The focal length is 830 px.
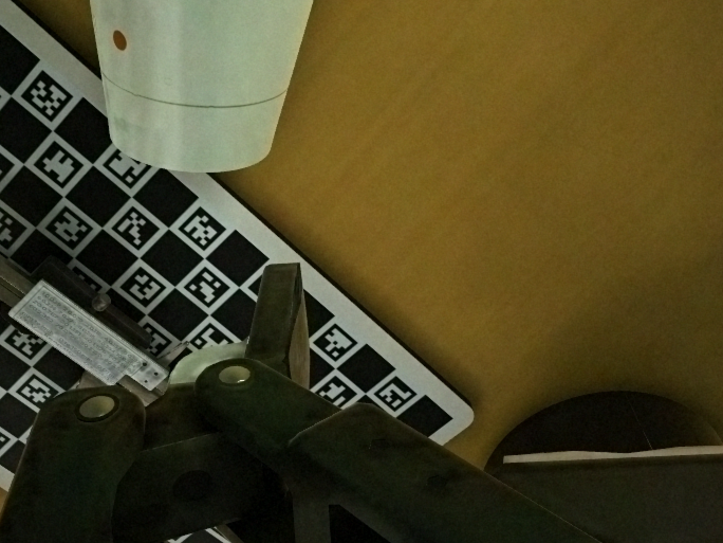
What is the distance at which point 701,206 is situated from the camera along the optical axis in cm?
35.5

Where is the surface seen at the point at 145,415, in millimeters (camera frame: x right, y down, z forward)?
(-30, 20, 114)

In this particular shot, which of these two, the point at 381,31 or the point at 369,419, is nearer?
the point at 369,419

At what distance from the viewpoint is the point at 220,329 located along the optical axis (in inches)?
14.71

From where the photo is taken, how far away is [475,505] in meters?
0.084

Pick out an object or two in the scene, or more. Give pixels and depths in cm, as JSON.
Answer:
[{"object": "grey metal caliper", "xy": [47, 289], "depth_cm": 34.6}]

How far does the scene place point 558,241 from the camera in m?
0.362

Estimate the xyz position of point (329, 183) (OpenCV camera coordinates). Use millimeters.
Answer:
(-14, -37, 349)

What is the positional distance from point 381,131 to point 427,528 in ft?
0.885

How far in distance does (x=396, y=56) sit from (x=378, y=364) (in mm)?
140

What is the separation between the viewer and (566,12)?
0.318 m

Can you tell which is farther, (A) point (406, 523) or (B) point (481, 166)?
(B) point (481, 166)

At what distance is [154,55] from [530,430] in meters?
0.247

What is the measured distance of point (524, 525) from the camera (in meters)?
0.081

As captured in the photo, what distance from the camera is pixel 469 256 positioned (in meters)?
0.365

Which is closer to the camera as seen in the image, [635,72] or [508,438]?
[635,72]

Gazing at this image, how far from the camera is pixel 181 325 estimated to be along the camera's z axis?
372mm
